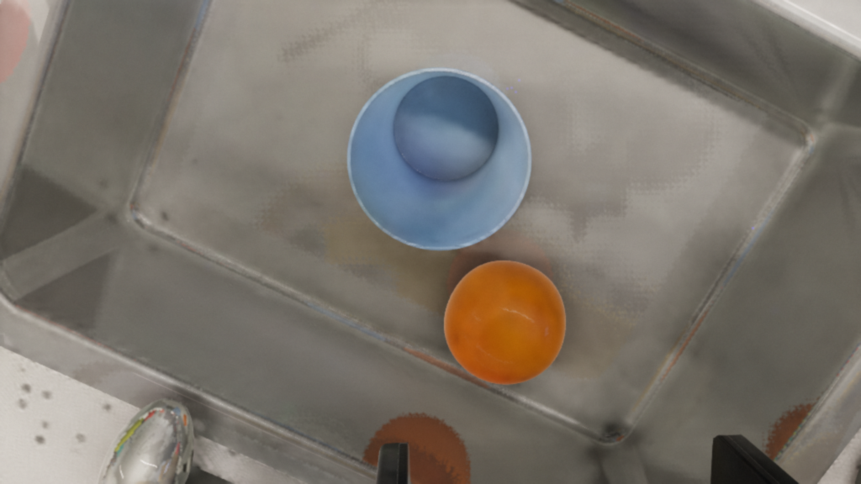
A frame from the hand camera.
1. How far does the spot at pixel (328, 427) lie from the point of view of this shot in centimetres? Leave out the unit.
21.6
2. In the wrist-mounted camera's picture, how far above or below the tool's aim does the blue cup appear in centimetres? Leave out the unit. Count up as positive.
7.2
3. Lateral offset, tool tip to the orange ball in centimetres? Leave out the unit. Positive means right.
-0.4
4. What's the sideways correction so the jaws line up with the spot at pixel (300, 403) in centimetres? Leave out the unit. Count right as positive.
-6.8
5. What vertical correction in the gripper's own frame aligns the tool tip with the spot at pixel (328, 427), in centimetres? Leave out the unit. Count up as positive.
-1.1
